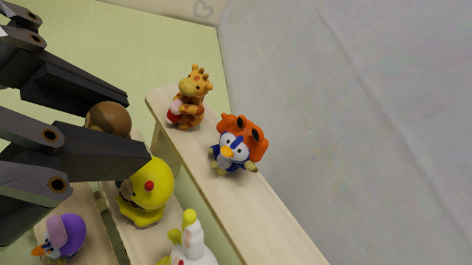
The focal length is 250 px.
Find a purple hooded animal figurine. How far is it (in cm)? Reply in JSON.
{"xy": [60, 240], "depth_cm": 16.4}
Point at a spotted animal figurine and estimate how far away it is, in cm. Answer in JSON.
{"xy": [187, 98], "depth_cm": 19.2}
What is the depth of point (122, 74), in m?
0.44
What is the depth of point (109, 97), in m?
0.15
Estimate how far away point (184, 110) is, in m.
0.18
